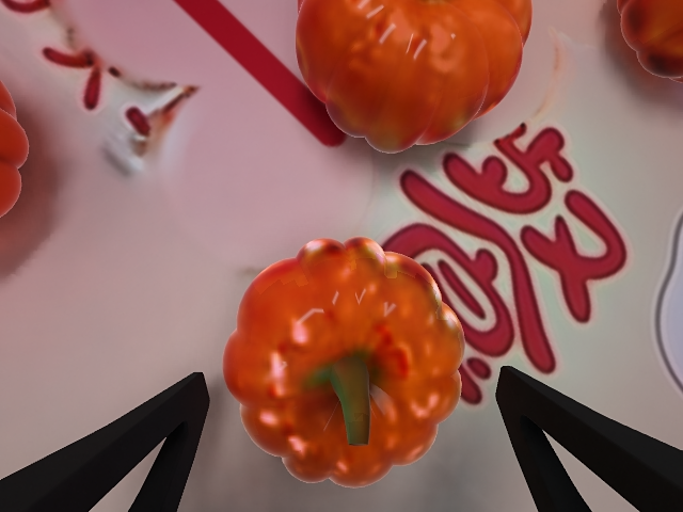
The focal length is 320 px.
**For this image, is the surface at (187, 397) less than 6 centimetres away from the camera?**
No.

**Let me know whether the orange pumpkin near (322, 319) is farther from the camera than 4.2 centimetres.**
Yes.

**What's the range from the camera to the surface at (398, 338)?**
9.2 centimetres.

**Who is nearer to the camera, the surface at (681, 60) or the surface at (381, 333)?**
The surface at (381, 333).

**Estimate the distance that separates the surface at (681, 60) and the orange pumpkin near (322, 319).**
20.1 centimetres.

